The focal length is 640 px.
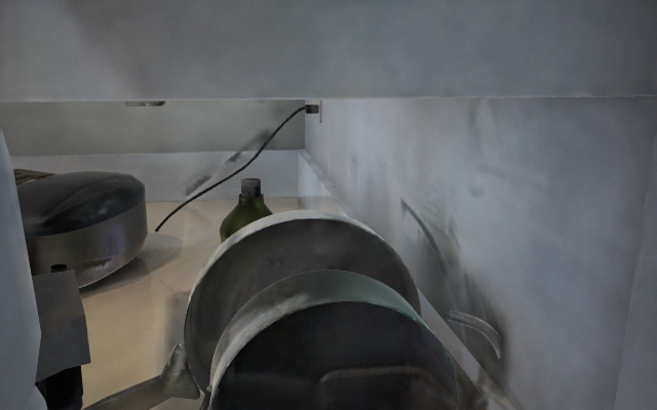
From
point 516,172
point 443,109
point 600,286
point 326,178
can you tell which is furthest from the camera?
point 326,178

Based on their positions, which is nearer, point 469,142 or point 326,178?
point 469,142

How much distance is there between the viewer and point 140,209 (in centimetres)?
141.7

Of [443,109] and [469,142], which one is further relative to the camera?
[443,109]

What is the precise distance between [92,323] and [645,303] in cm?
98.8

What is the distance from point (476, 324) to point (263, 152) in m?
1.384

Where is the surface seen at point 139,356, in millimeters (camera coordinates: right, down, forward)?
(-310, 247, 1047)

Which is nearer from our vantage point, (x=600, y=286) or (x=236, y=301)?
(x=600, y=286)

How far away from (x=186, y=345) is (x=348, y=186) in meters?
0.697

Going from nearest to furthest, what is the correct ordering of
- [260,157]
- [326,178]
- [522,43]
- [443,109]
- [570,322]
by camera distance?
[522,43] → [570,322] → [443,109] → [326,178] → [260,157]

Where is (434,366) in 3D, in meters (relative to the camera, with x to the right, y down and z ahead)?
(0.121, 0.185, 0.731)

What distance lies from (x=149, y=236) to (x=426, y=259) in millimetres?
943

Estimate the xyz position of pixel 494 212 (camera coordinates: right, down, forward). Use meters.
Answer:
(0.178, 0.008, 0.686)

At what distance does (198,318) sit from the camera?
2.705 ft

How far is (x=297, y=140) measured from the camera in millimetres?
2003

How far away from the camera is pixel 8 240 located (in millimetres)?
86

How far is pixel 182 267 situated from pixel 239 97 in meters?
1.140

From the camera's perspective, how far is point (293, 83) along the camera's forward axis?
349mm

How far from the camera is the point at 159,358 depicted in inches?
40.98

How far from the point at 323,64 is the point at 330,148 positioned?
4.093 feet

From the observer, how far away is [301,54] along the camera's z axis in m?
0.346

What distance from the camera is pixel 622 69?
383 mm

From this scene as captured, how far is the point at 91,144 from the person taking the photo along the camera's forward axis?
1891 millimetres
